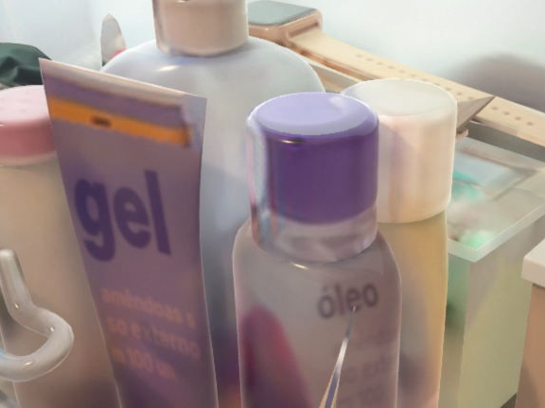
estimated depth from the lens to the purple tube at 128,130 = 22.6 centimetres
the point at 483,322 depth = 29.6 centimetres
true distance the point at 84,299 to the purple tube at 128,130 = 7.7 centimetres
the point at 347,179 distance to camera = 20.0 centimetres
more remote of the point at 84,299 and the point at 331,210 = the point at 84,299
